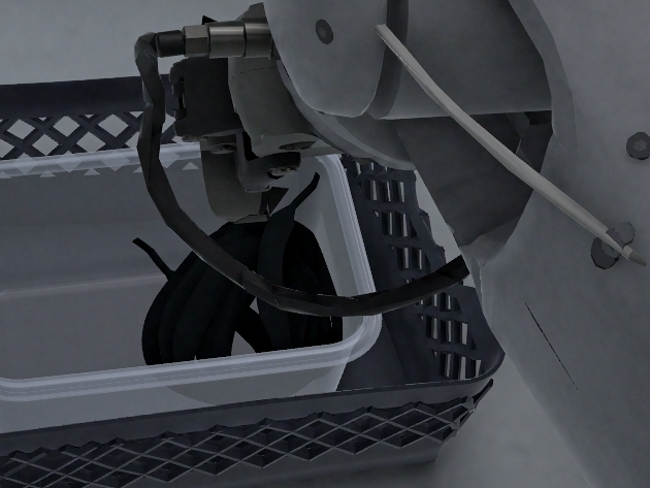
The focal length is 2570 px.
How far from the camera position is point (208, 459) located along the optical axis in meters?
0.833

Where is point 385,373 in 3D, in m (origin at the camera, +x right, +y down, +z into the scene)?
(0.021, 0.046, 0.901)

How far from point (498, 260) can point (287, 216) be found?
1.086 feet

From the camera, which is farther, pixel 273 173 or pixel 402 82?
pixel 273 173

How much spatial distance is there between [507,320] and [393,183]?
340 millimetres

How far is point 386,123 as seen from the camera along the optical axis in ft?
2.064

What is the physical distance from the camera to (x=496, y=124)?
0.616 metres

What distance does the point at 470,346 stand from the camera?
2.792ft

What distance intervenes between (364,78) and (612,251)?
0.244ft

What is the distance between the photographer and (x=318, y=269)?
900 mm

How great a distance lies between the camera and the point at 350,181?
0.928 metres

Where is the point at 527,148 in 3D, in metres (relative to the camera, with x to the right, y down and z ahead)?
(0.048, -0.023, 0.604)

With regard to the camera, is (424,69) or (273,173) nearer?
(424,69)

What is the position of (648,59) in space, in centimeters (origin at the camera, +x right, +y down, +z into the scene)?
(6.4, -3.7, 51.2)

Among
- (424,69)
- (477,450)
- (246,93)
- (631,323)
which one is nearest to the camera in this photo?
(631,323)

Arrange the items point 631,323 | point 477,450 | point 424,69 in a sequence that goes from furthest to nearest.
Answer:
point 477,450
point 424,69
point 631,323

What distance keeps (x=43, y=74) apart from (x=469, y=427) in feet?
0.728

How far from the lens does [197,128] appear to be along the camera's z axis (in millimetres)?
736

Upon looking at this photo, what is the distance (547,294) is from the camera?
537 millimetres

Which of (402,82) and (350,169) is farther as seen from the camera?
(350,169)

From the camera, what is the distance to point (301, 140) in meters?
0.718

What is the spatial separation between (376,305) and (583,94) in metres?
0.193

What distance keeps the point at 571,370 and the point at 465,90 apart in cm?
6.6
